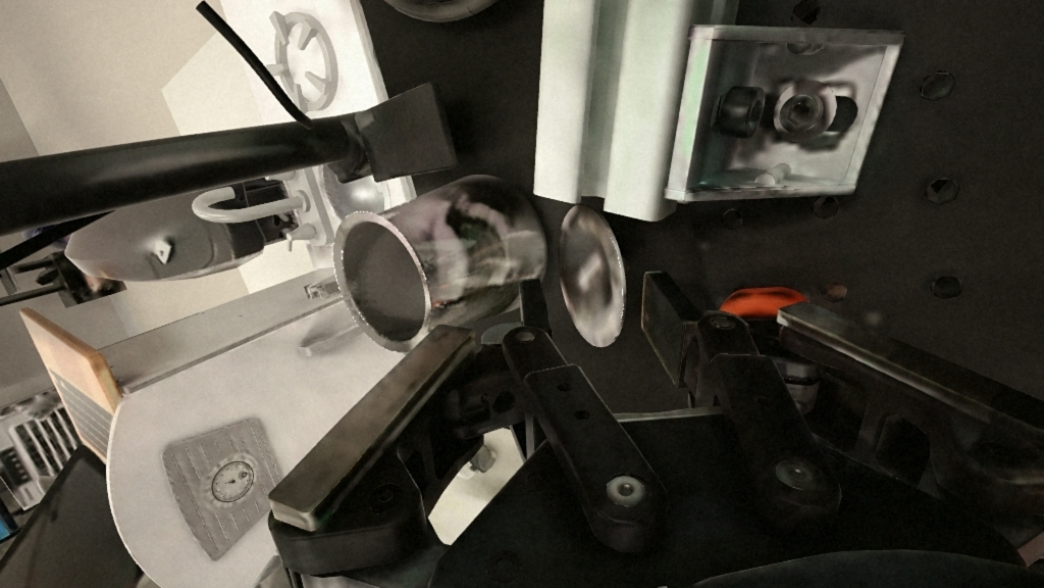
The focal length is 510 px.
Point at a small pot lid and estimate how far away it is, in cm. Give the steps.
Pixel: (590, 235)
Edges: (593, 207), (593, 346)
Size in pixels = 346 - 207 = 139 px
Real size ~ 5.4 cm
Distance = focal length * real size / size in pixels = 510 * 5.4 / 139 = 19.8 cm
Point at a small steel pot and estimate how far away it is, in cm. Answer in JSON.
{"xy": [452, 265], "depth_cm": 18.0}
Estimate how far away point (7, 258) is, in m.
0.156
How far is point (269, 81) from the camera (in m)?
0.195
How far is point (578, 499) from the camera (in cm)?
8.1
